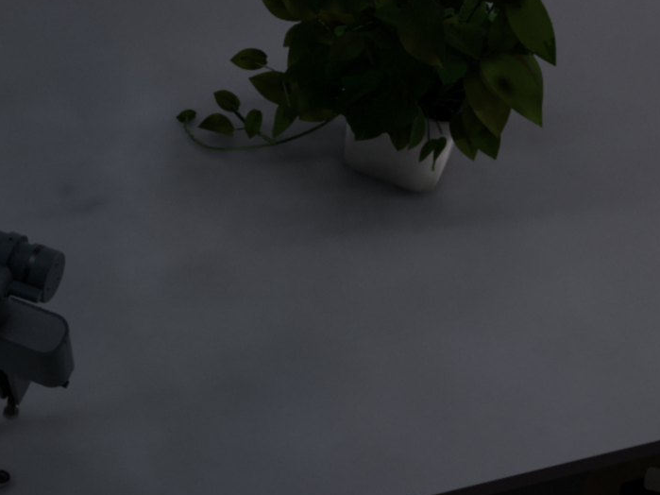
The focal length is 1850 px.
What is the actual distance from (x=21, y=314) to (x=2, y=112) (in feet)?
2.19

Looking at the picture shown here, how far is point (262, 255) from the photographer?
2329 mm

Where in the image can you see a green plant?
(415, 67)

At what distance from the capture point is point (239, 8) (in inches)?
108.01

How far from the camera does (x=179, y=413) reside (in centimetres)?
209.9

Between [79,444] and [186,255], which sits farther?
[186,255]

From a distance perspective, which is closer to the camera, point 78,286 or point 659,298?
point 78,286

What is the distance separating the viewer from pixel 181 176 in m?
2.42

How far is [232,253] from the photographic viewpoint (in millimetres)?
2323

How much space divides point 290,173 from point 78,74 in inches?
13.30

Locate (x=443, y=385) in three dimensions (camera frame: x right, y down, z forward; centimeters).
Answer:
(13.5, 16.5, 220.3)

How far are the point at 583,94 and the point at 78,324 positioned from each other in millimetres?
917

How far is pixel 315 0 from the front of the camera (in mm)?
2300

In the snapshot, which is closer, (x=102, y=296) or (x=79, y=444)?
(x=79, y=444)

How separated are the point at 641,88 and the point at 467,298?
1.971 ft

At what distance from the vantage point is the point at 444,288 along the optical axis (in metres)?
2.34

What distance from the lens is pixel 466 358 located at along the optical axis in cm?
224.7

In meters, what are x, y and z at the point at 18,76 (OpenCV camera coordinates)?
(-0.425, -0.234, 2.529)
